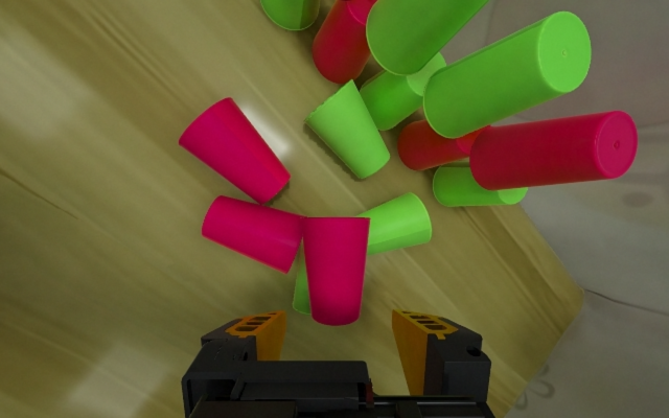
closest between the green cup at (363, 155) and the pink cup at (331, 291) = pink cup
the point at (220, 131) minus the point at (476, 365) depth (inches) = 3.5
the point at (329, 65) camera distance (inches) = 9.4
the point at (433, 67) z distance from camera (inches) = 8.0
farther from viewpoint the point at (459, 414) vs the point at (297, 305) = point at (297, 305)
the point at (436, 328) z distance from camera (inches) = 5.2
